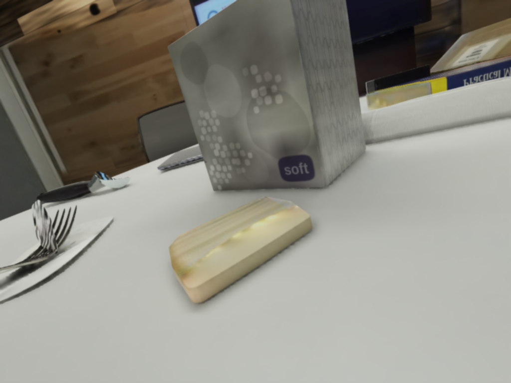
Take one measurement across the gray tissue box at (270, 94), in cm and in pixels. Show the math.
True size ≈ 15.0 cm
Opposite edges: (186, 106), (357, 83)
Size in pixels = √((357 − 186)² + (106 − 83)²) = 173 px
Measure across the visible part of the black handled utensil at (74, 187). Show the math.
True size ≈ 14.2 cm
Opposite edges: (35, 198), (113, 178)
Size in pixels = √((113 − 35)² + (198 − 178)²) = 81 px
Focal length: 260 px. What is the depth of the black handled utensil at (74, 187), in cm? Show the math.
Distance = focal length × true size ÷ size in pixels = 260 × 14.2 ÷ 81 = 45.6 cm
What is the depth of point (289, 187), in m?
0.196
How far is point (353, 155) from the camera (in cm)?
22.4
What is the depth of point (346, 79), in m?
0.213
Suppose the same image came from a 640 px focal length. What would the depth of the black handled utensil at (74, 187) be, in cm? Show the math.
Distance = focal length × true size ÷ size in pixels = 640 × 14.2 ÷ 81 = 112.2 cm
